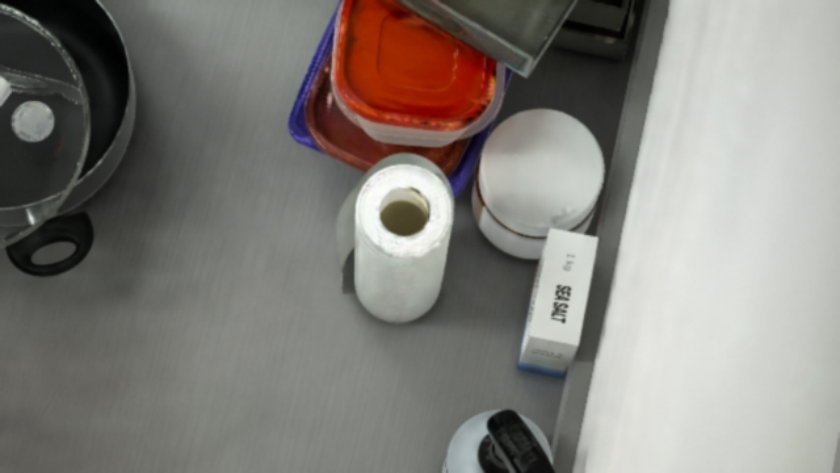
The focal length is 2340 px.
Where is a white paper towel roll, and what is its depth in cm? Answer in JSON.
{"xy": [406, 225], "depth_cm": 213.7}
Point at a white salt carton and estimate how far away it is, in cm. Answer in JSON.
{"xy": [574, 266], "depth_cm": 210.5}
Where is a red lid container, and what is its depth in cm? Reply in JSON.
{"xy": [382, 135], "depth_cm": 215.6}
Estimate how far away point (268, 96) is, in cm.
230.8
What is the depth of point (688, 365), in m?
1.299
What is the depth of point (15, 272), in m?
2.260
